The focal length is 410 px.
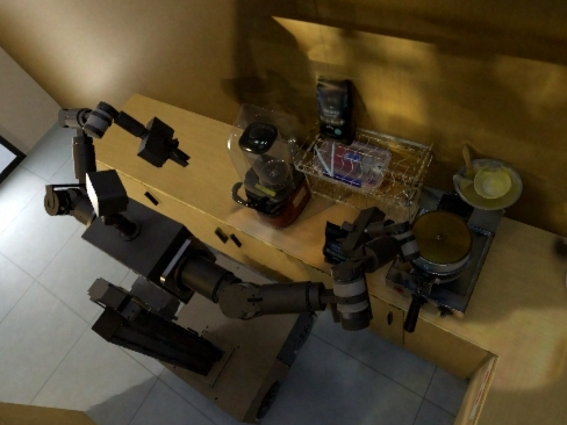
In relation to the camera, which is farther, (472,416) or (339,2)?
(472,416)

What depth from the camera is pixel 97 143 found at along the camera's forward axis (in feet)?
7.187

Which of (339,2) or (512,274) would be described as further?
(512,274)

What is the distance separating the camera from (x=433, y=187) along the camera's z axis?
1.304 metres

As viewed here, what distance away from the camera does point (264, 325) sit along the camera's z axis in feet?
6.126

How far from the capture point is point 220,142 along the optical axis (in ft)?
6.473

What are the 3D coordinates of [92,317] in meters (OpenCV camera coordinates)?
(-1.169, 0.633, 2.493)

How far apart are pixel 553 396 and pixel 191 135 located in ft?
5.782

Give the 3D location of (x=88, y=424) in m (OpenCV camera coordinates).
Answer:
(-0.997, 1.074, 2.113)

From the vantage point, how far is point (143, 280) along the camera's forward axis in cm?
136.7

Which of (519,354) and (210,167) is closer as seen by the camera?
(519,354)

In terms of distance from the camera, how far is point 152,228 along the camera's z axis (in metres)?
1.149

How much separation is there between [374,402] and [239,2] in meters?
1.757

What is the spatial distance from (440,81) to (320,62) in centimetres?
38.1

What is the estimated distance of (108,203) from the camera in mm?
981

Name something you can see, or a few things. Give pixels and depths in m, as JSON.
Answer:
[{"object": "black coffee bag", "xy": [337, 107], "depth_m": 1.333}]

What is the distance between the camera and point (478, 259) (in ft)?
4.369

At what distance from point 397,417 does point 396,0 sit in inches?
67.12
